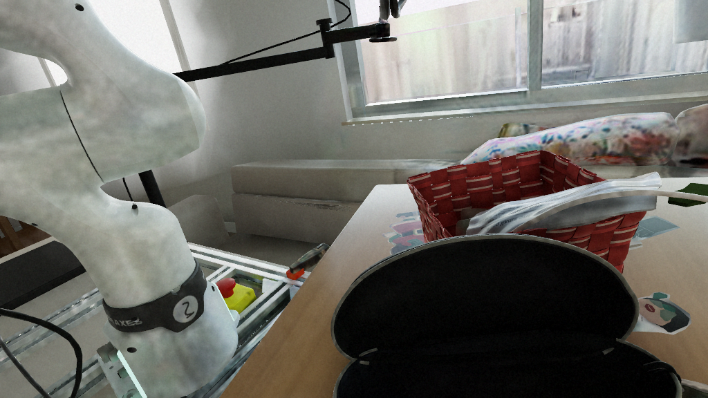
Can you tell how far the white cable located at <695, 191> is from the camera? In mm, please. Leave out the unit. 207
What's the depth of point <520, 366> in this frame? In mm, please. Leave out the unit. 206
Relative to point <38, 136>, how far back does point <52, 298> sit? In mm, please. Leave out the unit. 518
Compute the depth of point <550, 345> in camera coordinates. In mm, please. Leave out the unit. 202
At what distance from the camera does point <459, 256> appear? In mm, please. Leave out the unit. 219
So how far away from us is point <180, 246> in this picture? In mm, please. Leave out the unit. 454
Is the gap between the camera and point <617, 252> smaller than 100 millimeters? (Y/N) N
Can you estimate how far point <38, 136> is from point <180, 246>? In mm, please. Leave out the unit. 182
